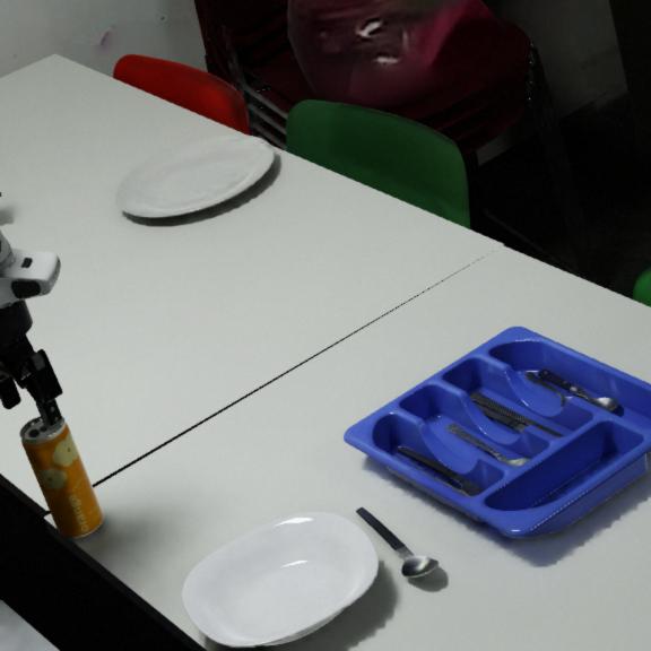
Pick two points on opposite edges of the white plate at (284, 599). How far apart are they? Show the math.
Physical span ≈ 21.2 cm
Opposite edges: (195, 624), (368, 538)
Span in the image = sqrt((368 - 195)^2 + (624 - 538)^2) = 193 px
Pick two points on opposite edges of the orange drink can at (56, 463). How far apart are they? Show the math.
Physical span ≈ 15.4 cm
Opposite edges: (38, 417), (85, 535)
Span in the image = sqrt((85 - 38)^2 + (535 - 417)^2) = 127 px
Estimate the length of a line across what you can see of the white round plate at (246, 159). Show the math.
Physical span ≈ 26.2 cm
Opposite edges: (115, 202), (273, 149)
Span in the image = sqrt((273 - 115)^2 + (202 - 149)^2) = 167 px
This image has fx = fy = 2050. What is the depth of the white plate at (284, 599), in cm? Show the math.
Depth = focal length * physical span / span in the image = 2050 * 21.2 / 193 = 225.2 cm
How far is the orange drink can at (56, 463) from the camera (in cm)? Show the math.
Depth = focal length * physical span / span in the image = 2050 * 15.4 / 127 = 248.6 cm
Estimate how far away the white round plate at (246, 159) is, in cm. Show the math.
Depth = focal length * physical span / span in the image = 2050 * 26.2 / 167 = 321.6 cm
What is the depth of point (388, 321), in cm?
274.0
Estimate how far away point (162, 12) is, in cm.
415.3
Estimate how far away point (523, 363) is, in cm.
254.3
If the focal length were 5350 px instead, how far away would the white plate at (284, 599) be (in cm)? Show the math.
Depth = focal length * physical span / span in the image = 5350 * 21.2 / 193 = 587.7 cm
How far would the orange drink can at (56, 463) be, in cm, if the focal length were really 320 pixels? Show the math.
Depth = focal length * physical span / span in the image = 320 * 15.4 / 127 = 38.8 cm
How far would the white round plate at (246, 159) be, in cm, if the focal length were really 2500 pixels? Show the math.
Depth = focal length * physical span / span in the image = 2500 * 26.2 / 167 = 392.2 cm
